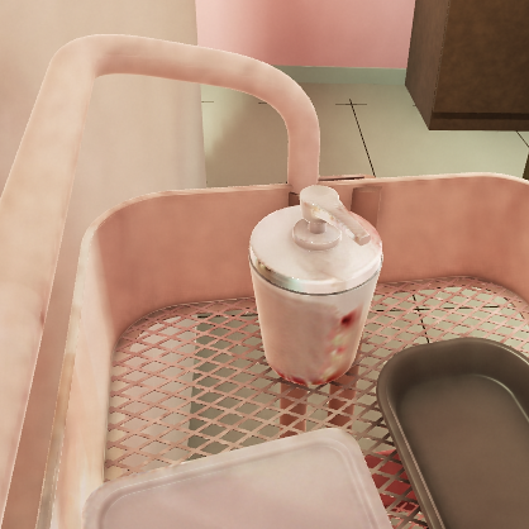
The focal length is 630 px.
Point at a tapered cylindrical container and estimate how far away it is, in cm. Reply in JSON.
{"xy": [301, 347], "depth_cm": 36.0}
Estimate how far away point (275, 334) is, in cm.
36.2
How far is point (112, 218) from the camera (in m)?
0.366
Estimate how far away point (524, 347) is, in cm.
142.9
